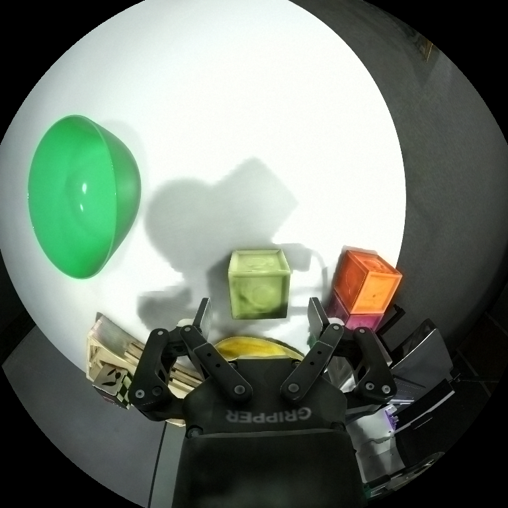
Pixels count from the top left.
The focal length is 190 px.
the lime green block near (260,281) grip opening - 5.3cm.
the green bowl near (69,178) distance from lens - 13.9cm.
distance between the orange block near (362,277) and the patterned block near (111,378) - 50.8cm.
